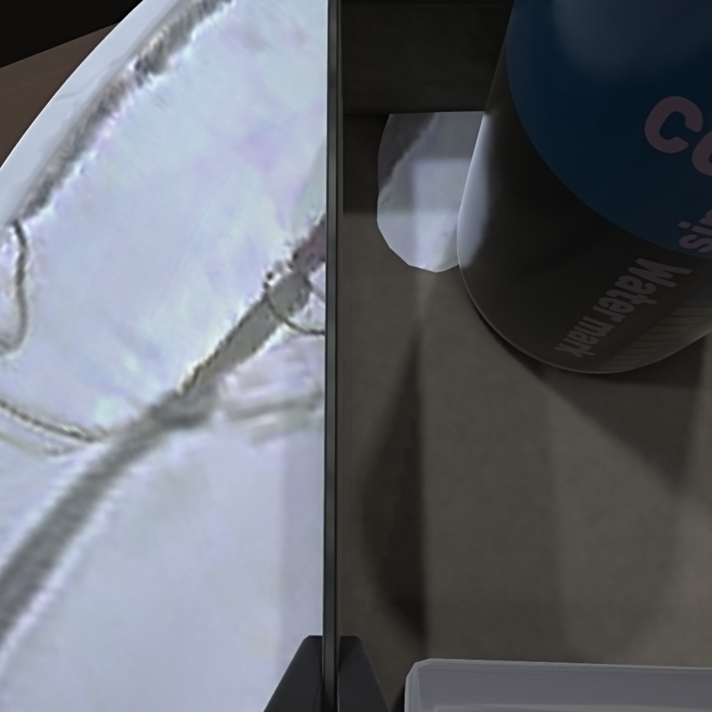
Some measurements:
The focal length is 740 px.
Query: Tell me the distance from the camera to the spot at pixel (587, 179). Round it. Answer in a sentence.
Result: The depth is 10 cm.
Query: Which is the more distant of the spot at pixel (215, 509) and the spot at pixel (645, 288)? Answer in a sentence.
Result: The more distant is the spot at pixel (215, 509).
Query: The spot at pixel (211, 92) is how far from the camera? Round it. Tell me briefly.
Result: 20 cm from the camera.
Query: Please verify whether the lens is less than 10 cm from the spot at pixel (215, 351). Write 1 for yes and 0 for no.
Result: 0
Query: Is the spot at pixel (682, 297) more than 8 cm from where the picture was taken? Write 1 for yes and 0 for no.
Result: 1
Query: the depth at the spot at pixel (493, 60)? Round it. Answer in a sentence.
Result: Its depth is about 17 cm.
